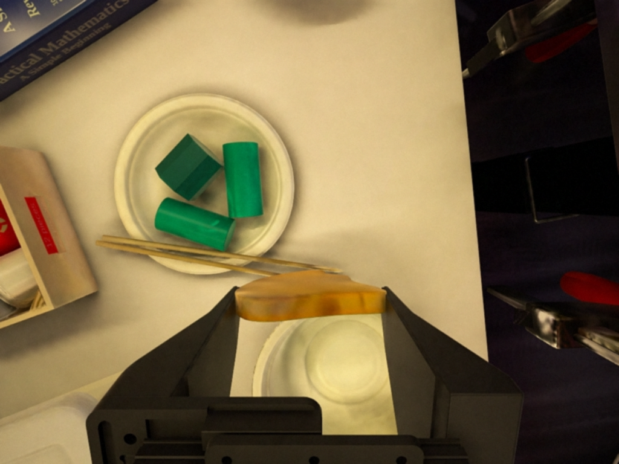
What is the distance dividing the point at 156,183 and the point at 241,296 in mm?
222

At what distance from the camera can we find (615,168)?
32.5cm

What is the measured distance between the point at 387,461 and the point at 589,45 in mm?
1327

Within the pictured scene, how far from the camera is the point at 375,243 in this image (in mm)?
350

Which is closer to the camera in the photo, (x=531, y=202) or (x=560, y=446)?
(x=531, y=202)

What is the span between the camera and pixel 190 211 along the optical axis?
0.32 metres

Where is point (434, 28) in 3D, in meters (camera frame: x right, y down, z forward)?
(0.106, -0.173, 0.334)

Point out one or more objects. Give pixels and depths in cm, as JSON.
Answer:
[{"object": "green block", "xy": [194, 157], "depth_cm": 30.5}, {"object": "wooden box", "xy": [56, 240], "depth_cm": 32.3}, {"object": "green roller", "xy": [248, 193], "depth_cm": 31.6}, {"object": "wooden chopstick", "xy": [116, 239], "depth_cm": 33.0}]

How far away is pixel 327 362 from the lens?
0.35 meters

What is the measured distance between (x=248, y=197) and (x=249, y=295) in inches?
6.52

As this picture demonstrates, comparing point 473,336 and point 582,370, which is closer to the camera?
point 473,336

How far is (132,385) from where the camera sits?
0.361 ft

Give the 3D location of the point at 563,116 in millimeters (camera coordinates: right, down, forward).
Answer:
(690, -312, 1069)

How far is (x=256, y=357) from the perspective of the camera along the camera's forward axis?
36.0 centimetres

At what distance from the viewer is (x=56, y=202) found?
340 millimetres

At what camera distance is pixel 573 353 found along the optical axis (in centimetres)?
112.5

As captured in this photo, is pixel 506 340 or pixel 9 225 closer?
pixel 9 225

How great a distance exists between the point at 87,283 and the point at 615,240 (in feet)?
4.22
